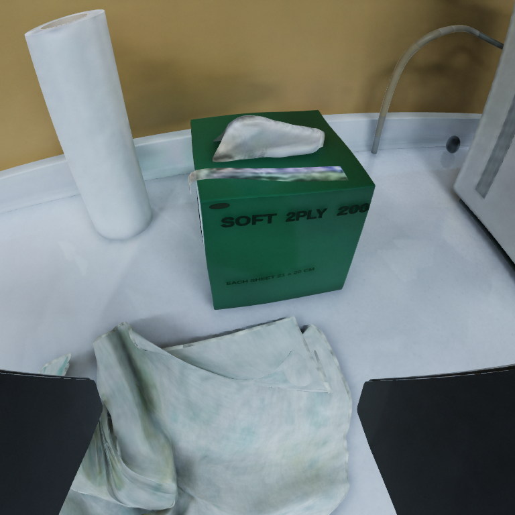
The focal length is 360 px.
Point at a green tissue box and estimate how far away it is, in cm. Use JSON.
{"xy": [288, 237], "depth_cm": 24.4}
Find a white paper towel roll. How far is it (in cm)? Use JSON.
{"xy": [71, 65], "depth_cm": 21.0}
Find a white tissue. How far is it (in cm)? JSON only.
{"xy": [260, 131], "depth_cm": 21.9}
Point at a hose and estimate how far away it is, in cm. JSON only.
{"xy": [385, 102], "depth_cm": 37.8}
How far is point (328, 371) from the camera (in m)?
0.248
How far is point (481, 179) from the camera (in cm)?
33.1
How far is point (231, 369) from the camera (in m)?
0.237
